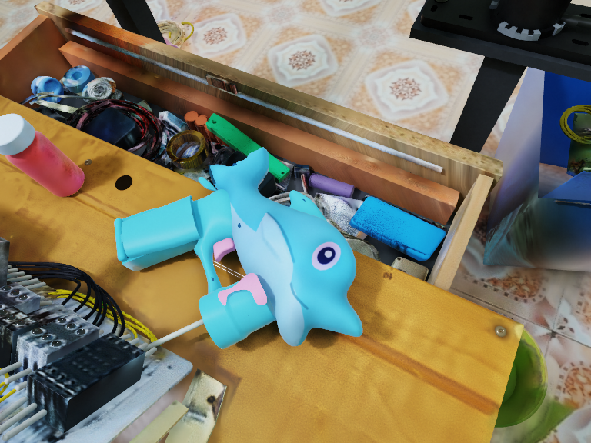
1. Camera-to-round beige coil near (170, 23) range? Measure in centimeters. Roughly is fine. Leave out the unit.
163
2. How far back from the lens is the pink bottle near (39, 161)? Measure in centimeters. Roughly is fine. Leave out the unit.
34
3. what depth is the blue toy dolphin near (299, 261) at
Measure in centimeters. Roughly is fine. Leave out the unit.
27
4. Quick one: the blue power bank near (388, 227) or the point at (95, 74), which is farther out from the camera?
point at (95, 74)
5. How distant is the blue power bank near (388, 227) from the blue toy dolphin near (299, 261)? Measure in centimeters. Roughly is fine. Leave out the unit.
21
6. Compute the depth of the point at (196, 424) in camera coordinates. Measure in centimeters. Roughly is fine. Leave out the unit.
28
